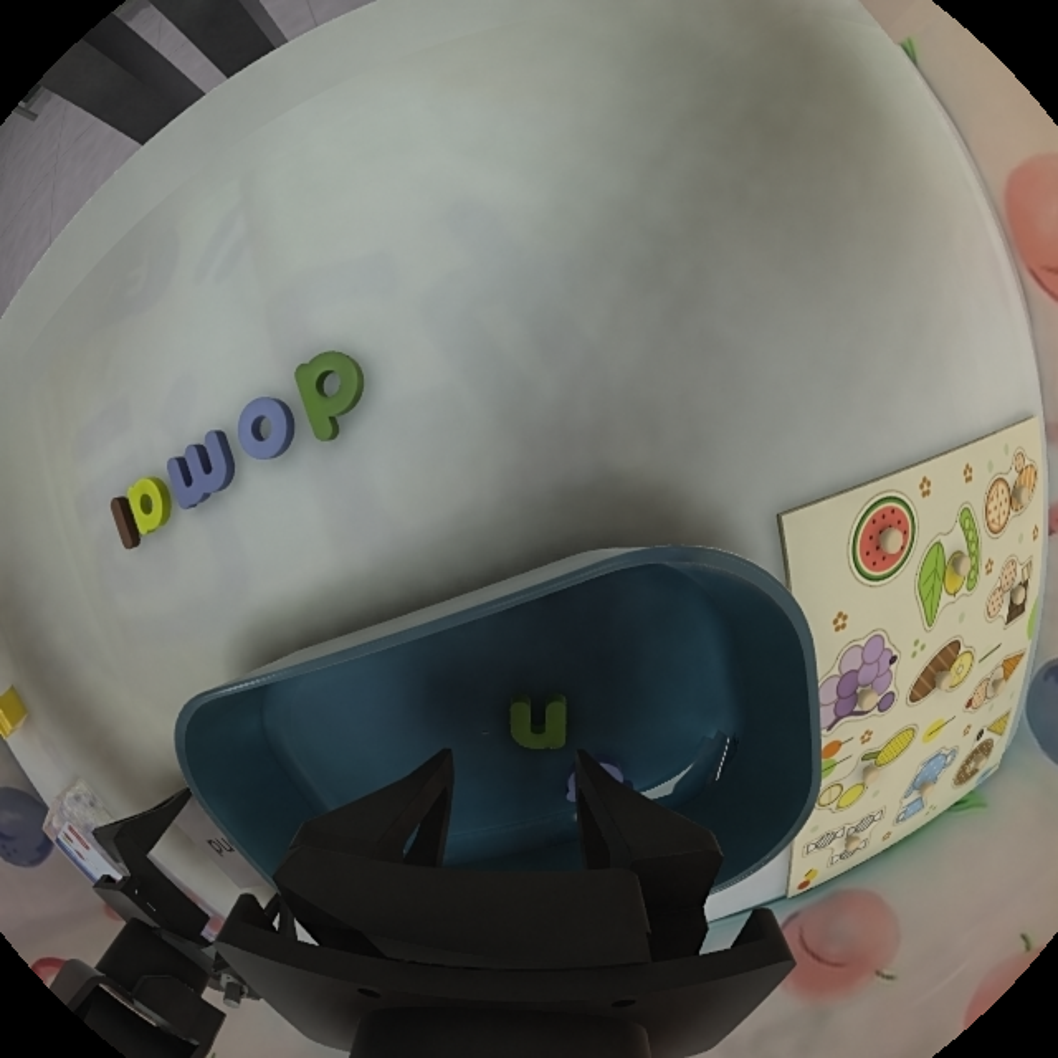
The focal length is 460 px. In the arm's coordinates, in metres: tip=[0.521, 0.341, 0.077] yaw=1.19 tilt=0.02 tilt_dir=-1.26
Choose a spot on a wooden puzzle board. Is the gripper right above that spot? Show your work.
Wooden puzzle board: at (822, 599)
Going straight down, the gripper lands at: (517, 718)
Error right in the image ≈ 0.133 m
Error up in the image ≈ 0.048 m
Image right, in the arm's axes = (cos(yaw), sin(yaw)) = (cos(1.19), sin(1.19)) = (0.372, 0.928)
Image up, in the arm's axes = (-sin(yaw), cos(yaw)) = (-0.928, 0.372)
Move = error right · image right + error up · image up = 0.133 · (0.372, 0.928) + 0.048 · (-0.928, 0.372) = (0.005, 0.141) m
Target = tip + move = (0.521, 0.341) + (0.005, 0.141) = (0.526, 0.482) m
Distance to move = √(0.005² + 0.141²) = 0.141 m
Lined up (within 0.02 m)? 0.141 ≥ 0.02, so no
